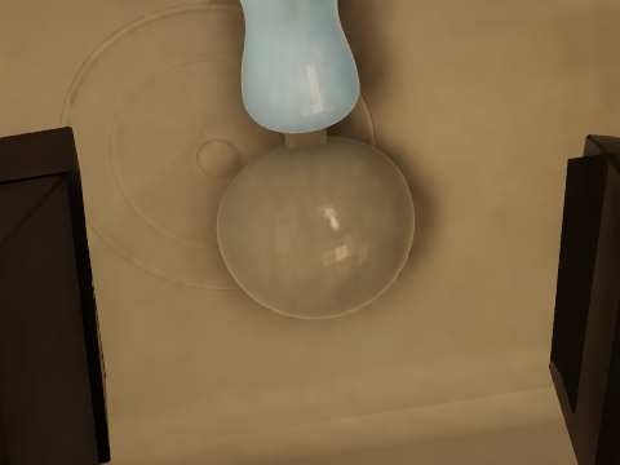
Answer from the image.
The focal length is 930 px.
Q1. What's the z-distance of the toy scoop at <299, 242> from the camera? (in metres)
A1. 0.153

Q2. Does the surface at <495, 146> lie beyond 0.13m of the camera? Answer yes or no.
A2. Yes

Q3. If I drew a straight line from the toy scoop at <299, 242> to the surface at <415, 237>, how long would it be? (in metres)
A3. 0.031

